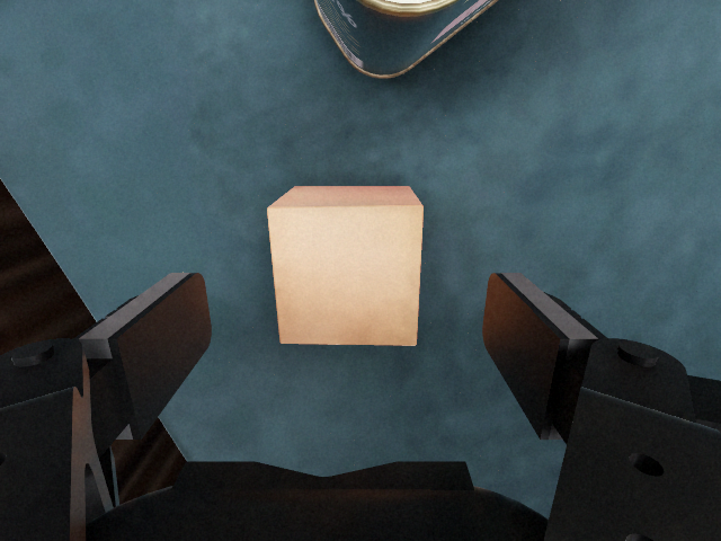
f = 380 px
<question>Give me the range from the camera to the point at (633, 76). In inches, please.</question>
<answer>6.0</answer>
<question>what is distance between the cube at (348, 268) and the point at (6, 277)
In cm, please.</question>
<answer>25.8</answer>
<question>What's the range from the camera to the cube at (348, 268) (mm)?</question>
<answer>127</answer>
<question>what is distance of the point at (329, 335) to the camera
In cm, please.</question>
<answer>13.6</answer>
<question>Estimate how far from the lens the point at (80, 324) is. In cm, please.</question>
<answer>30.1</answer>
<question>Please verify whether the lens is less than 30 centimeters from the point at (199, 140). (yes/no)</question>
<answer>yes</answer>
